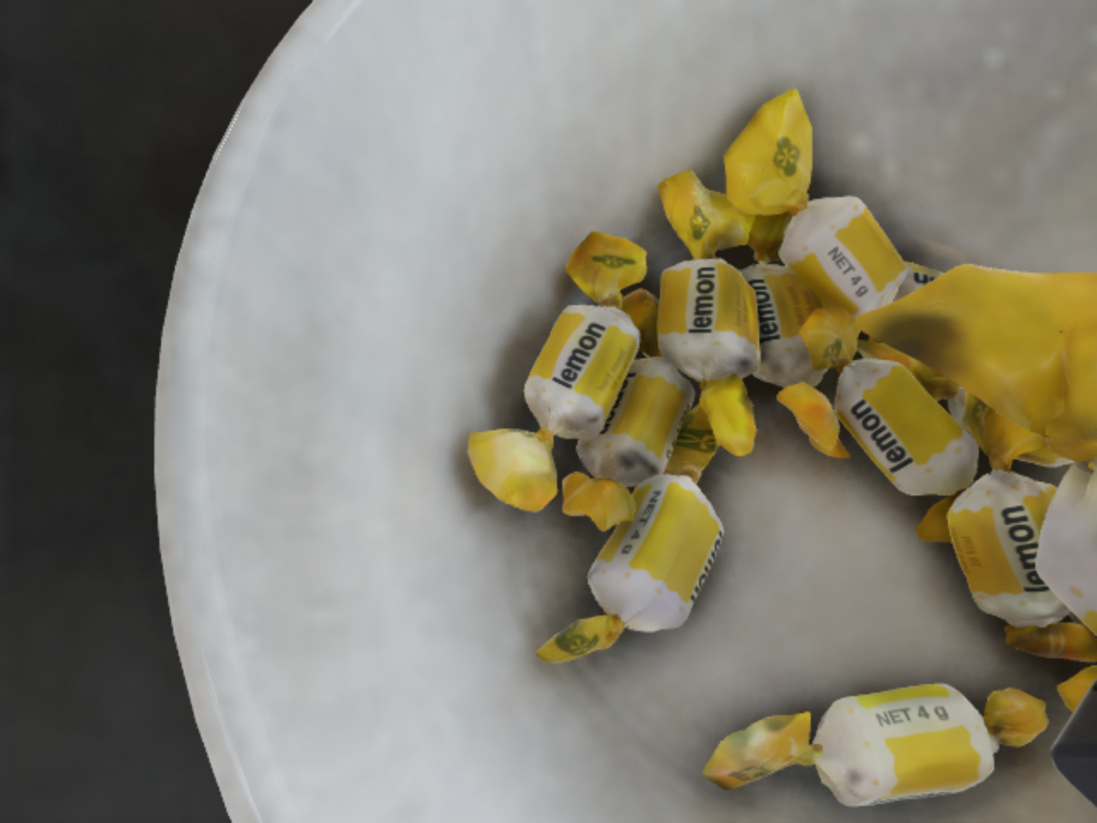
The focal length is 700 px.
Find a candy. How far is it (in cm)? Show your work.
Location: (955, 743)
Endpoints: (701, 773), (1046, 723)
Span in the image = √((1046 − 701)² + (773 − 723)²) = 349 px
Actual span ≈ 5.2 cm
Depth = focal length × actual span / span in the image = 700 × 5.2 / 349 = 10.4 cm
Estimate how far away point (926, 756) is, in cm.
9.5
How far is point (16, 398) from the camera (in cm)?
14.0
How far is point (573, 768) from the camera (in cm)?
9.3
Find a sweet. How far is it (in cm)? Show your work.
Location: (868, 407)
Endpoints: (857, 442), (928, 393)
Span in the image = √((928 − 857)² + (442 − 393)²) = 86 px
Actual span ≈ 1.4 cm
Depth = focal length × actual span / span in the image = 700 × 1.4 / 86 = 11.4 cm
